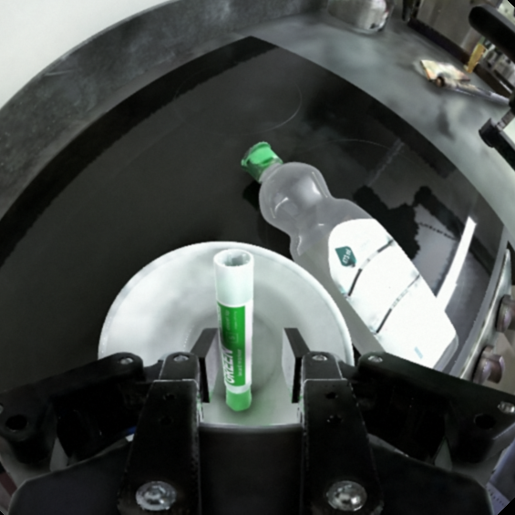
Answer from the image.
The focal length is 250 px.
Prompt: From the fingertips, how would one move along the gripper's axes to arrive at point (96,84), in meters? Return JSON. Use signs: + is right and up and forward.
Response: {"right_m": -0.220, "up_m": 0.286, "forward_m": 0.131}

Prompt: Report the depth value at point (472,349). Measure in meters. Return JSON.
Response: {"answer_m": 0.176}

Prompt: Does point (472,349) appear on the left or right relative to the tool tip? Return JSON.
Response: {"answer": "right"}

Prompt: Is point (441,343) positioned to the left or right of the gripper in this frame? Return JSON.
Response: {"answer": "right"}

